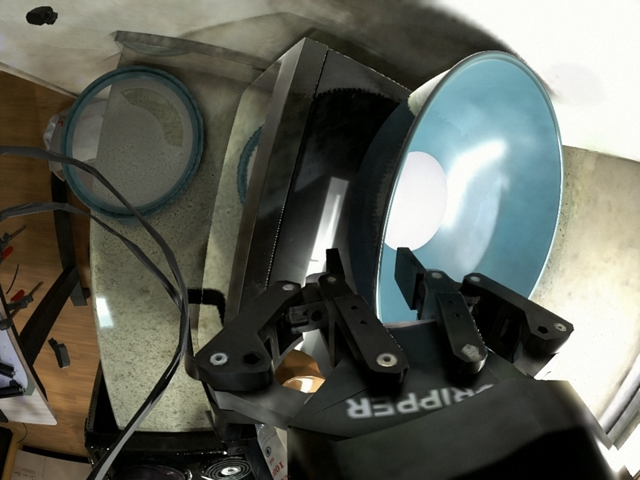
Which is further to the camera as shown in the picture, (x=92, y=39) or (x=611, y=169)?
(x=92, y=39)

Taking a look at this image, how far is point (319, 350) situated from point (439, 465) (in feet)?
1.02

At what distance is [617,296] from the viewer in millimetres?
220

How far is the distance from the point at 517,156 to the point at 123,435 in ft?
1.37

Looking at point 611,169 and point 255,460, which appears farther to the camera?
point 255,460

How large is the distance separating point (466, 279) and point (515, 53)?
207 mm

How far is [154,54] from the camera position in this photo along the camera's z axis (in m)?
0.32

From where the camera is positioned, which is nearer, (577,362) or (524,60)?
(524,60)

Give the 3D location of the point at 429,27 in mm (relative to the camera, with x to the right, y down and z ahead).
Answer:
(93, -180, 184)

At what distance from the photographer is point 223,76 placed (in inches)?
16.63

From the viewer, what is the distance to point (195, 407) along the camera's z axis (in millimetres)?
596

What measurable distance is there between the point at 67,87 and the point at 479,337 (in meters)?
1.15

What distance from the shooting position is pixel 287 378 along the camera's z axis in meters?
0.25

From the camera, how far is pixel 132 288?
1.505 feet

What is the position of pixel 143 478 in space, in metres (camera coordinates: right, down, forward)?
(-0.447, 0.604, 0.449)

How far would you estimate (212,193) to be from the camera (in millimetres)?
481

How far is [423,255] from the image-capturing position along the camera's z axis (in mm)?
339
